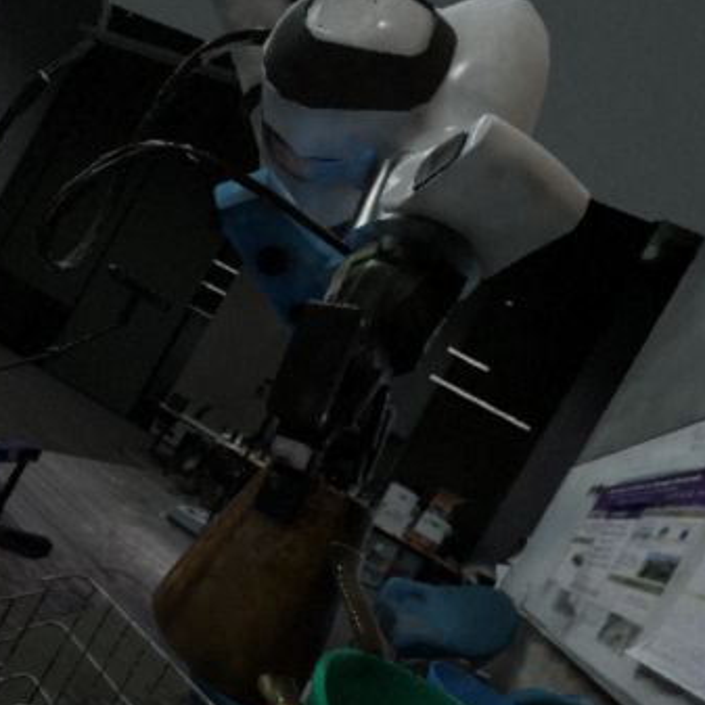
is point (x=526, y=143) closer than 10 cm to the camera no
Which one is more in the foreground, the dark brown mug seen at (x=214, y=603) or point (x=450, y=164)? dark brown mug seen at (x=214, y=603)
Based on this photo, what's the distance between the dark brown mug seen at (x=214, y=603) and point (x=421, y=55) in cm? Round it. 31
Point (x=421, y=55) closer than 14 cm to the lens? no
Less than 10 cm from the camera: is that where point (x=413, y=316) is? no
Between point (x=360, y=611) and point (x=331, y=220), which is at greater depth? point (x=331, y=220)
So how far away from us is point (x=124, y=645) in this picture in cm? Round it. 116
